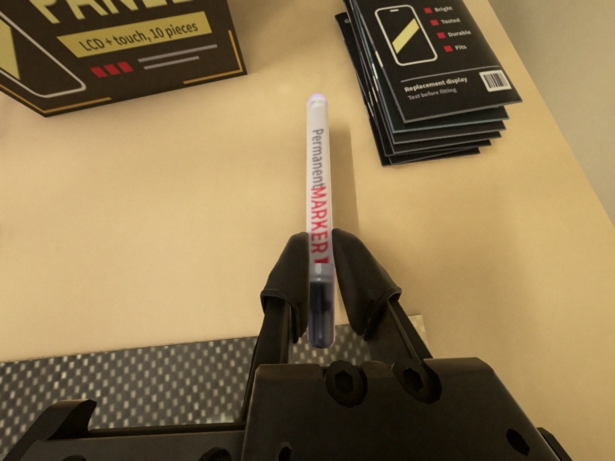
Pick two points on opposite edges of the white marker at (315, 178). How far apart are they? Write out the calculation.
Physical size ≈ 1.5 cm
Opposite edges: (306, 178), (330, 178)
Size in the image = 330 - 306 = 24 px
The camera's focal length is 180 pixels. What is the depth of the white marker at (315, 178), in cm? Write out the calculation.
Depth = focal length × physical size / size in the image = 180 × 1.5 / 24 = 11.2 cm
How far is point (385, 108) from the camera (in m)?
0.128
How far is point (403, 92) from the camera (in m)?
0.118
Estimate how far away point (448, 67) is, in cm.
12.2
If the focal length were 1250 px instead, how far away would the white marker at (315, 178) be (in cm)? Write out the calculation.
Depth = focal length × physical size / size in the image = 1250 × 1.5 / 24 = 78.1 cm
